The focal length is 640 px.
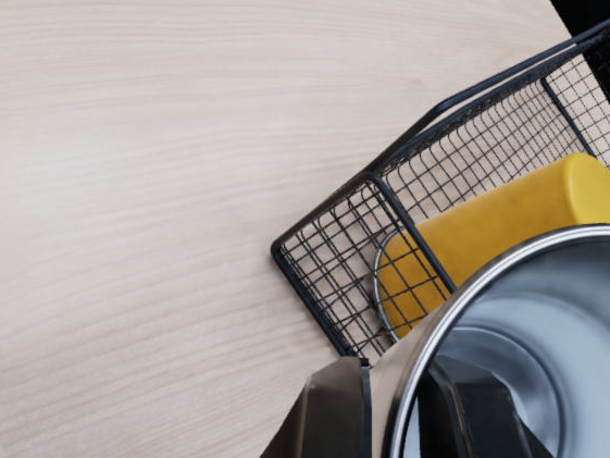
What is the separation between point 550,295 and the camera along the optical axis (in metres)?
0.133

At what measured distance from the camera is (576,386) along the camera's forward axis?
0.521ft

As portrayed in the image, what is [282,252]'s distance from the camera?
0.299 metres

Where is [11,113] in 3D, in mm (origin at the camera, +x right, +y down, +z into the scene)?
(-125, -51, 252)

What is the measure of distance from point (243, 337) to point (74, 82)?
5.46 inches

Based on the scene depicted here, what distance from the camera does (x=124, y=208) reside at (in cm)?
26.4

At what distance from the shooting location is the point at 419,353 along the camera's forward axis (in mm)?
86

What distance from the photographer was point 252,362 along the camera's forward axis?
26.6 cm

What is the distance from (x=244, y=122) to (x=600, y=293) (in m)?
0.228

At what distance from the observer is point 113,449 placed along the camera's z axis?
0.714 feet

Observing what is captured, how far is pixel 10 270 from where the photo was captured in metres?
0.225

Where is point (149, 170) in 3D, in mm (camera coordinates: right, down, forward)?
(-69, -27, 278)

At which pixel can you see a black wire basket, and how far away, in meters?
(435, 131), 0.277 meters

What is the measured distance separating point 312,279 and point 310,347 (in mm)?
34
